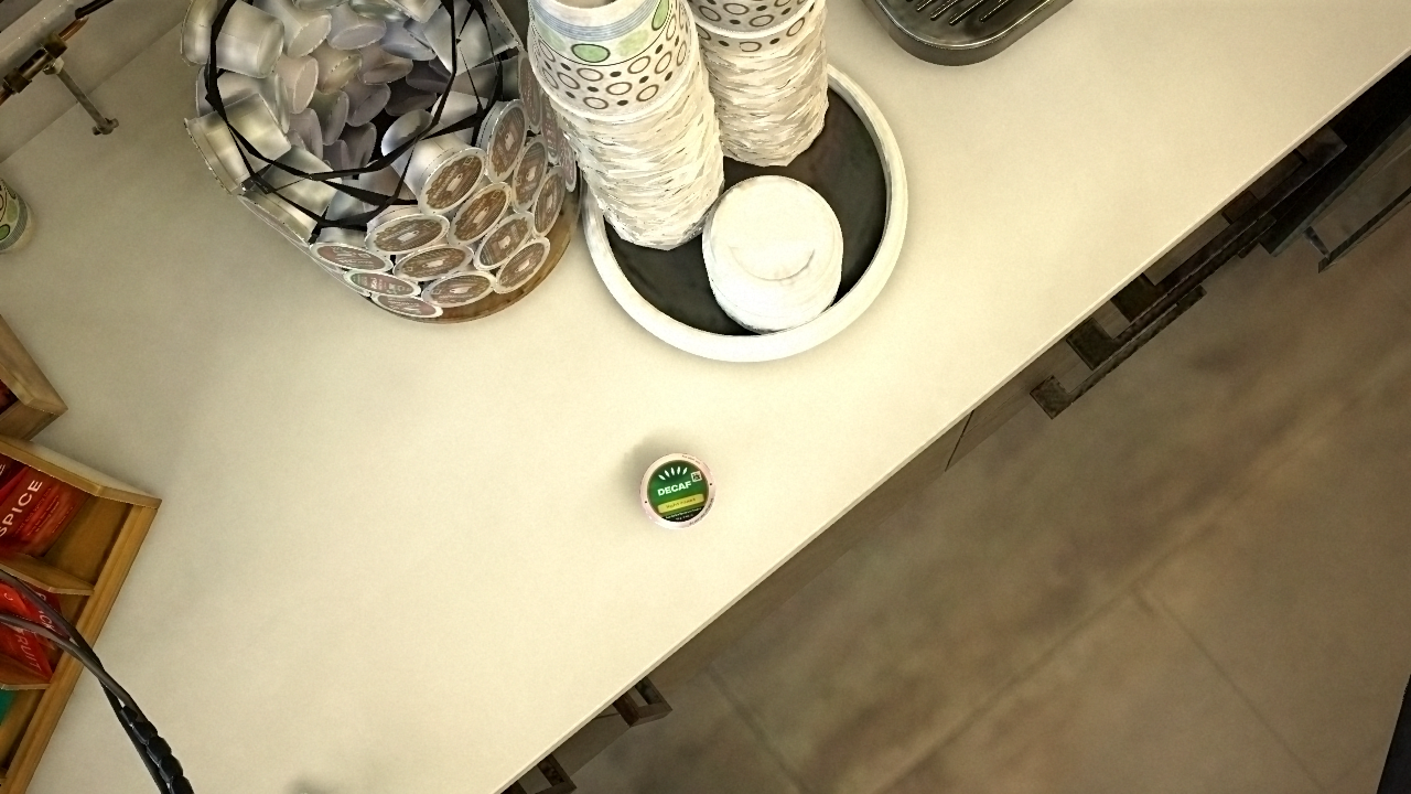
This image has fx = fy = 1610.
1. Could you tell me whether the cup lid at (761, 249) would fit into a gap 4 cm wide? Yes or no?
no
